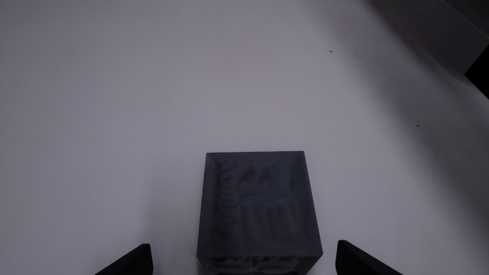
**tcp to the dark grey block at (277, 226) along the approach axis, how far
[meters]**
~0.010 m.

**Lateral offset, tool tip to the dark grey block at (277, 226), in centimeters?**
1.5 cm right.

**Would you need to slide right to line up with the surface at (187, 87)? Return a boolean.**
False

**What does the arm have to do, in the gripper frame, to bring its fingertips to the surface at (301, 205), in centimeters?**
2.7 cm right, 1.1 cm up, 1.9 cm forward.

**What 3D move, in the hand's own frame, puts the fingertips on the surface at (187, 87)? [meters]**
0.054 m left, 0.047 m up, 0.170 m forward.

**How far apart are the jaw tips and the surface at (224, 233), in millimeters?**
~13 mm.

